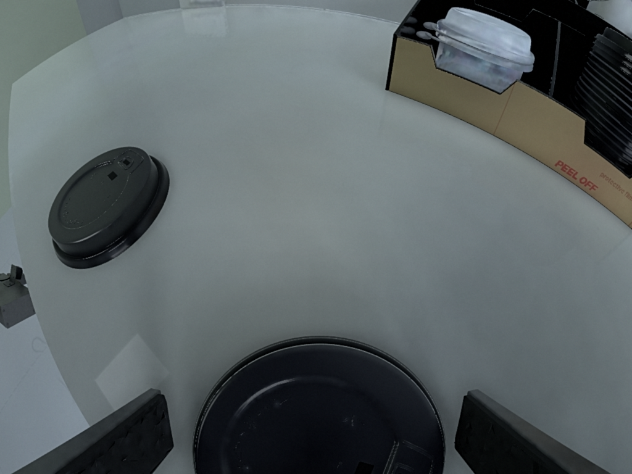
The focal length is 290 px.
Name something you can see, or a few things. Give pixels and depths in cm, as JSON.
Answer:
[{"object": "stacked white lid", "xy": [474, 33], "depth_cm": 15.4}]

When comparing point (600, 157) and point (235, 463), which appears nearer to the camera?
point (235, 463)

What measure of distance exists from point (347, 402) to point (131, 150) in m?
0.179

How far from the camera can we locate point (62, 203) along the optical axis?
12.9cm

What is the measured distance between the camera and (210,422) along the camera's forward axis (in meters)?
0.073

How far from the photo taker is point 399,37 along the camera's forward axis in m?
0.177

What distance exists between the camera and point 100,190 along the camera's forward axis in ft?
0.439

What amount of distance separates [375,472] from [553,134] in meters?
0.228

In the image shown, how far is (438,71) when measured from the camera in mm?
179

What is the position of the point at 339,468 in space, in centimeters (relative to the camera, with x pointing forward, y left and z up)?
(6.6, -0.7, -6.9)

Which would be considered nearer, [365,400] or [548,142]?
[365,400]

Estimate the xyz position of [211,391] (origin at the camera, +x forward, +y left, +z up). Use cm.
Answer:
(8.8, 3.7, -5.5)

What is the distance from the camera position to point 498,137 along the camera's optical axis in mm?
184

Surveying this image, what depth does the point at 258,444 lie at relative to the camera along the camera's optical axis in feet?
0.231

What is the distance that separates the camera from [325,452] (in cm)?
6.9

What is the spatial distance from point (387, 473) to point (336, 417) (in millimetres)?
25

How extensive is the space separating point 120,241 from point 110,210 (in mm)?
18

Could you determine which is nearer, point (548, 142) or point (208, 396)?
point (208, 396)
